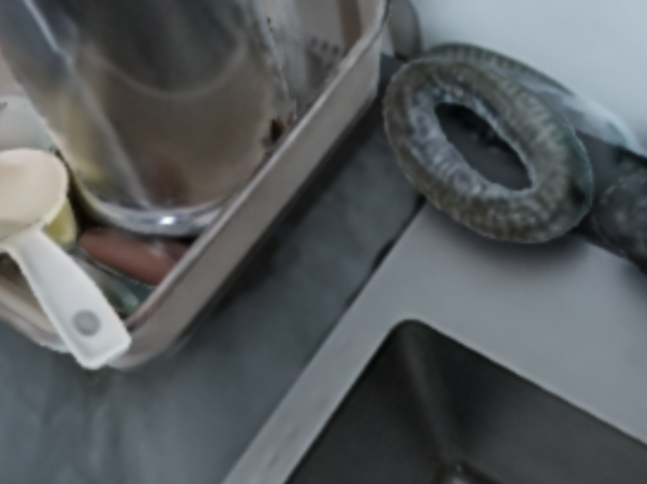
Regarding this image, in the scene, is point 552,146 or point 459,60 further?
point 459,60

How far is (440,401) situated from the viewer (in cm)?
50.6

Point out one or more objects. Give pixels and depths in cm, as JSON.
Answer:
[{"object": "red knife handle", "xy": [125, 263], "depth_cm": 46.4}, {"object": "ring scourer", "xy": [569, 182], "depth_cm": 41.7}]

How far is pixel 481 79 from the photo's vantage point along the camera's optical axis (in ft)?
1.50

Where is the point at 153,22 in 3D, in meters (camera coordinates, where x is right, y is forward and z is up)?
(-0.067, 0.373, 0.087)

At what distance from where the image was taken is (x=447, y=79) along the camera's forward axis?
464 mm

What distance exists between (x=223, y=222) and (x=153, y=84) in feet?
0.21

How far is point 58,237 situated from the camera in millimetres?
481

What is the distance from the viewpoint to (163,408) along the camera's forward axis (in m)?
0.44

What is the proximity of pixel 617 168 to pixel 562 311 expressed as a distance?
81mm

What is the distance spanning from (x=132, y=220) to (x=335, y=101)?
0.396 feet

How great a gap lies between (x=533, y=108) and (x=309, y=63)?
0.455 ft

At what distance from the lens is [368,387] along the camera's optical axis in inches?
17.15

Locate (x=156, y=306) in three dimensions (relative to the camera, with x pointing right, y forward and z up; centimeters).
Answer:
(-6.7, 38.5, -2.6)

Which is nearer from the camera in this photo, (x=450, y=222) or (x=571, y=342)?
(x=571, y=342)

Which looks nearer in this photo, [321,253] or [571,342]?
[571,342]

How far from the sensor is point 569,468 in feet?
1.52

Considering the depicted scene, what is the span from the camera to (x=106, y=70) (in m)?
0.39
